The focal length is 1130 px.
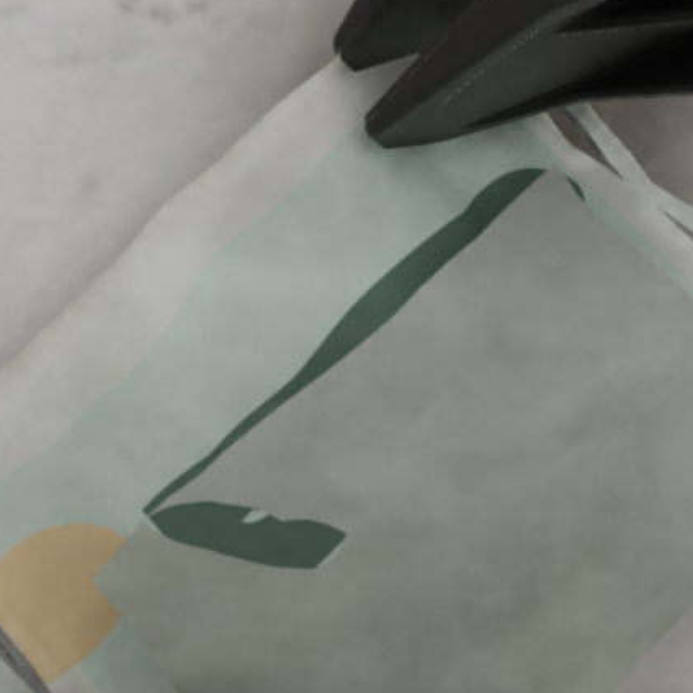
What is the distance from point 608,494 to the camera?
143mm

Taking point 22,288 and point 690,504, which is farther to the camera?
point 22,288

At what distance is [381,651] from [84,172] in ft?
0.339

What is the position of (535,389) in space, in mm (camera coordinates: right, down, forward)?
(25, 6, 150)

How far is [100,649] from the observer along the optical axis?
0.145m

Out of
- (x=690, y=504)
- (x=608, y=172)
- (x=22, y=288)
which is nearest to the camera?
(x=690, y=504)

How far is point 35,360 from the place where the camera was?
0.154m

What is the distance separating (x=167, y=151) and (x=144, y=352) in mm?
59

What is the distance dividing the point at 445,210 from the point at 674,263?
0.033m

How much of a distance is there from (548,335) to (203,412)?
0.156 feet

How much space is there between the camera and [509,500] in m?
0.147

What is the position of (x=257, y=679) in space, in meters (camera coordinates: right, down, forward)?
(-0.011, 0.041, 0.141)

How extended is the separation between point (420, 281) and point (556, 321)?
0.063 ft

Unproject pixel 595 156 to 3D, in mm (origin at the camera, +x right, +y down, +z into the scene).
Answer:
(45, -34, 202)

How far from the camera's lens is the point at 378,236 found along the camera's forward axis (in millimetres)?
156

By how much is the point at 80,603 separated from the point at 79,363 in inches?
1.23

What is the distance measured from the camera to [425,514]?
14.7 cm

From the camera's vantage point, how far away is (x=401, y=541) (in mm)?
146

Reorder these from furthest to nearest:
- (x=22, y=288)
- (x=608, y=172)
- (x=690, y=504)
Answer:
(x=22, y=288), (x=608, y=172), (x=690, y=504)

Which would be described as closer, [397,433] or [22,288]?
[397,433]

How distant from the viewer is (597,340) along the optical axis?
151 millimetres

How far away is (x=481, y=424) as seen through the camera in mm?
149
